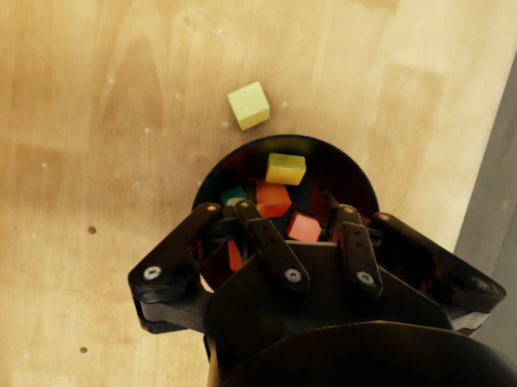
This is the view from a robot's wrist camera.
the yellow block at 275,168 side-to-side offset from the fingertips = 0.3 cm left.
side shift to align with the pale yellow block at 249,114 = 2.8 cm left.
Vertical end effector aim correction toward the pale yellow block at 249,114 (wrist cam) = Up.
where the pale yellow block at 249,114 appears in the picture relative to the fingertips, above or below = Above.
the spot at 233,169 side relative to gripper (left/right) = Left.
